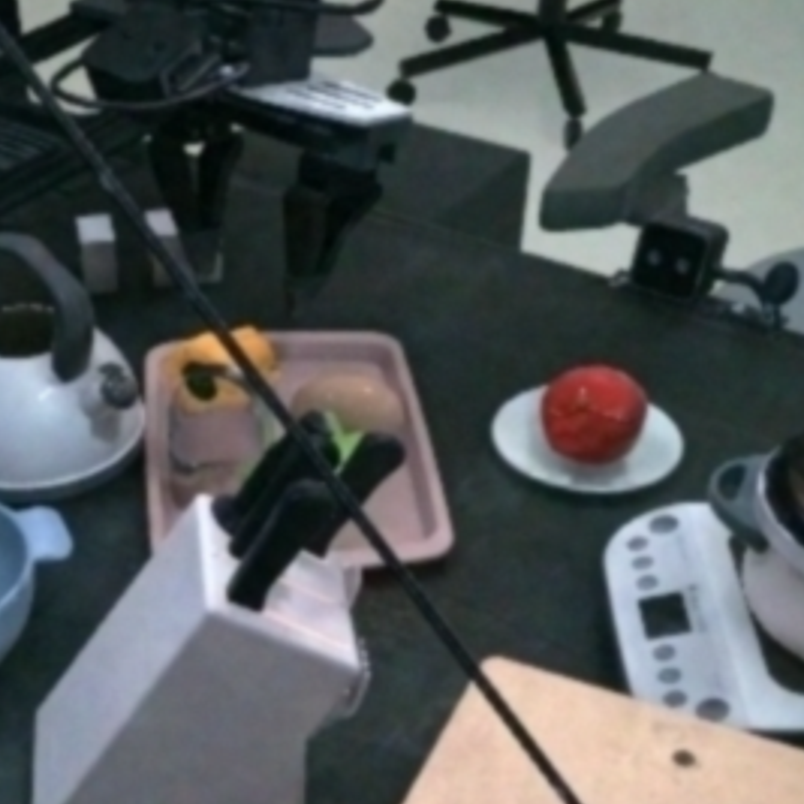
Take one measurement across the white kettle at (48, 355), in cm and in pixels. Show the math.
Physical size: about 12.3 cm
Edge pixels: (7, 502), (71, 274)
Apparent size = sqrt((71 - 7)^2 + (502 - 274)^2) = 237 px
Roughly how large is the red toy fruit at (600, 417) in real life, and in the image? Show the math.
Physical size: about 5.3 cm
Edge pixels: (542, 417), (647, 417)
Apparent size = 647 - 542 = 105 px
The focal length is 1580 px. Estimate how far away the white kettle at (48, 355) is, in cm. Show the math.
Distance from the camera = focal length * physical size / apparent size = 1580 * 12.3 / 237 = 82.0 cm
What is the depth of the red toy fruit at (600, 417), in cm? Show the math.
Distance from the camera = focal length * physical size / apparent size = 1580 * 5.3 / 105 = 79.8 cm
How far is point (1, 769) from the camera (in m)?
0.68
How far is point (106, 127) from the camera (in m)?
1.15
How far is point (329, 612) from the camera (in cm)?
58.3
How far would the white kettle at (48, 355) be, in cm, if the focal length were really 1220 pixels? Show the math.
Distance from the camera = focal length * physical size / apparent size = 1220 * 12.3 / 237 = 63.3 cm
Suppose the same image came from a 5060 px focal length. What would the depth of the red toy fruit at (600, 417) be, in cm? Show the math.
Distance from the camera = focal length * physical size / apparent size = 5060 * 5.3 / 105 = 255.4 cm
